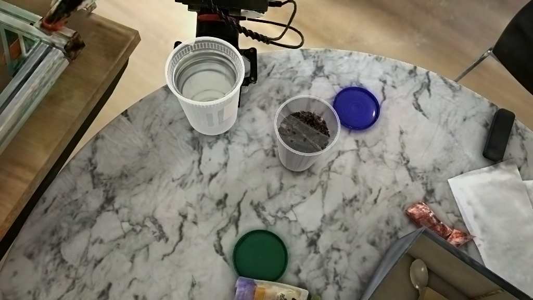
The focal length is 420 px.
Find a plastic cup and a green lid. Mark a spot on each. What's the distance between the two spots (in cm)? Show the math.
Plastic cup: pixel (306, 145), depth: about 61.6 cm
Green lid: pixel (268, 261), depth: about 66.5 cm
Offset across the image: about 19.0 cm
Depth offset = 66.5 - 61.6 = 4.9 cm
Straight-line distance = sqrt(offset across the image^2 + depth offset^2) = sqrt(19.0^2 + 4.9^2) = 19.6 cm
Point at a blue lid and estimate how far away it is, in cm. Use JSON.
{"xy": [355, 108], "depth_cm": 77.8}
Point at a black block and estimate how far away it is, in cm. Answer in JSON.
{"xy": [505, 116], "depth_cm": 77.5}
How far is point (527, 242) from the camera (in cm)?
70.2
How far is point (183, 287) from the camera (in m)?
0.64
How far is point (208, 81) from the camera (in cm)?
70.4
